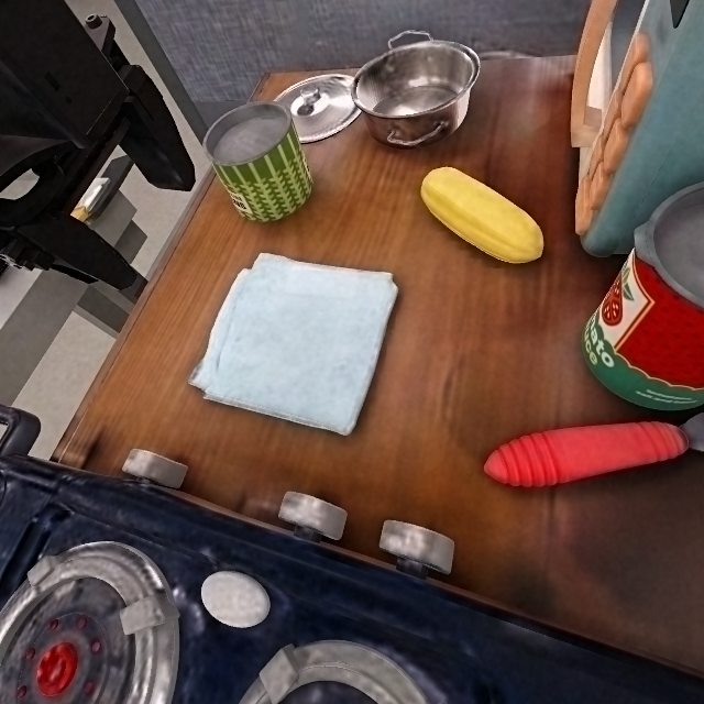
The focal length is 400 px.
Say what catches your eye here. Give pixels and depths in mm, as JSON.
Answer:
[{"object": "blue cloth", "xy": [317, 352], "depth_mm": 230}, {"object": "silver pot", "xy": [430, 89], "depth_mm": 328}, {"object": "yellow toy corn cob", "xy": [517, 231], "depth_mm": 217}, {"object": "red fork", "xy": [590, 443], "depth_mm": 168}, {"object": "red tomato can", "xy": [630, 352], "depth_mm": 164}]

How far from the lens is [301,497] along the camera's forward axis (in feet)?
0.54

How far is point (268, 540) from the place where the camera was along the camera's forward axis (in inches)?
6.04

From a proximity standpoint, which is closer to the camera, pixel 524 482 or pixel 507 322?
pixel 524 482

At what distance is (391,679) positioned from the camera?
12.4 cm

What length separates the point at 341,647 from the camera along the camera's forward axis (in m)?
0.13

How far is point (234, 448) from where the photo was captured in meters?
0.22

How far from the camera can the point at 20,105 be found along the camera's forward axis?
117 mm

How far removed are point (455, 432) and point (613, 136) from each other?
148 millimetres

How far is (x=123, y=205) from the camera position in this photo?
1.279 feet

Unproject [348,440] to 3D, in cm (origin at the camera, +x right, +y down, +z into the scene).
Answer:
(-0.2, 4.7, 20.9)

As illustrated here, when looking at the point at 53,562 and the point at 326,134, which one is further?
the point at 326,134

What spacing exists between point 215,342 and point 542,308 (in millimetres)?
197

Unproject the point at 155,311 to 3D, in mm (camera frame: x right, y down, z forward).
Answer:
(-140, -29, 283)

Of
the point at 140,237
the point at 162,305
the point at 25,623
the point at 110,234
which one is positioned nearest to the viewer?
the point at 25,623

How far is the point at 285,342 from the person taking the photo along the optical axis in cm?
23.8

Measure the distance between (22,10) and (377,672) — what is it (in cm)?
21.3

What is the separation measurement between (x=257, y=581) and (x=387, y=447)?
0.09m
